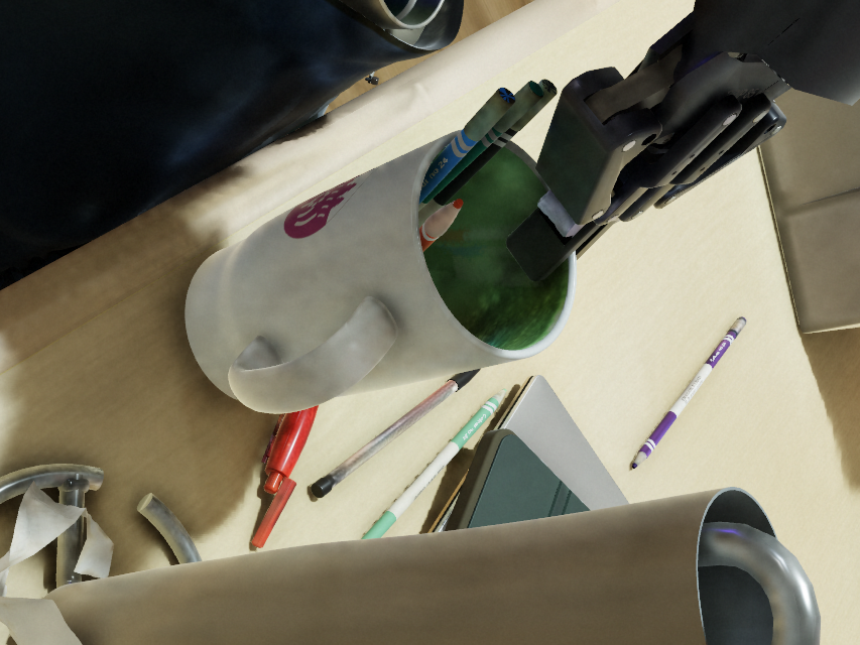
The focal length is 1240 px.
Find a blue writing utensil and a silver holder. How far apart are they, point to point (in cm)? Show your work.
Blue writing utensil: at (469, 131), depth ≈ 42.1 cm
Silver holder: at (768, 558), depth ≈ 25.9 cm
Difference in the image plane ≈ 12.6 cm
Depth difference = 42.1 − 25.9 = 16.2 cm
Total distance = √(difference in the image plane² + depth difference²) = √(12.6² + 16.2²) = 20.5 cm
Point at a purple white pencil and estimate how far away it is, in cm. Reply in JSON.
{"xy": [705, 372], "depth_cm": 82.2}
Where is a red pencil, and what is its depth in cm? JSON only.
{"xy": [437, 230], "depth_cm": 40.6}
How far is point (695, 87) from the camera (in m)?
0.39
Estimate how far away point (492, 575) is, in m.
0.31
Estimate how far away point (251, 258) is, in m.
0.49
